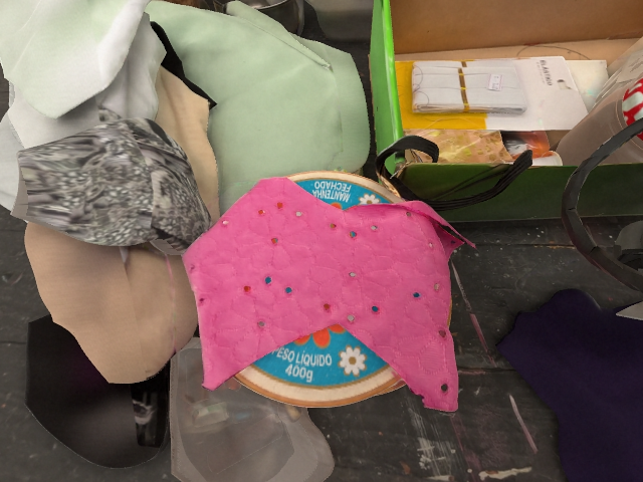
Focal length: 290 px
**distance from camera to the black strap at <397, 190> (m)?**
0.178 m

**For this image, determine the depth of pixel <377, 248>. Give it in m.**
0.165 m

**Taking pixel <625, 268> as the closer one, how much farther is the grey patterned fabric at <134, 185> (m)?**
0.055 m

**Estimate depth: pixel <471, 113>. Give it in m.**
0.278 m

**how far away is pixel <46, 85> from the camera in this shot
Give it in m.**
0.186 m

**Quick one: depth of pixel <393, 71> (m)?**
0.191 m

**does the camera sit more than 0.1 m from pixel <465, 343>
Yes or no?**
Yes

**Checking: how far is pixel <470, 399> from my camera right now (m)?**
0.214 m

